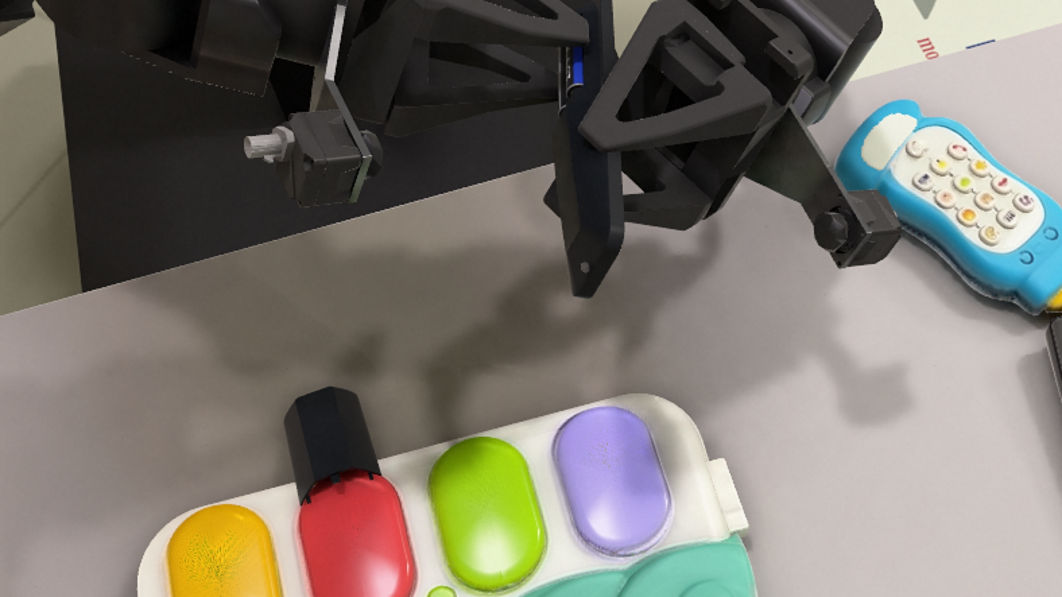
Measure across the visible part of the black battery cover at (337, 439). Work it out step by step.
Actual size ≈ 3.9 cm
Endpoints: (289, 454), (367, 430)
Size in the image = √((367 - 289)² + (454 - 430)²) = 82 px
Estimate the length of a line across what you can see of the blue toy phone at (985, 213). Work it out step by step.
Actual size ≈ 6.4 cm
Endpoints: (948, 262), (1016, 175)
Size in the image = √((1016 - 948)² + (262 - 175)²) = 110 px
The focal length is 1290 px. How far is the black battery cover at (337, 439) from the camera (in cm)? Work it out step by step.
Depth = focal length · actual size / size in the image = 1290 · 3.9 / 82 = 61.4 cm
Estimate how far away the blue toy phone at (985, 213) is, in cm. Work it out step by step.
Depth = focal length · actual size / size in the image = 1290 · 6.4 / 110 = 75.1 cm
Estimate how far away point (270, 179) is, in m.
1.375
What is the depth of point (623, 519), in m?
0.609
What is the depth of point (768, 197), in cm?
74.3
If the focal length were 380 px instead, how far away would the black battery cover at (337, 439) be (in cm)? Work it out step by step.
Depth = focal length · actual size / size in the image = 380 · 3.9 / 82 = 18.1 cm
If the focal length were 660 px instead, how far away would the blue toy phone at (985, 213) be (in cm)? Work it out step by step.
Depth = focal length · actual size / size in the image = 660 · 6.4 / 110 = 38.4 cm
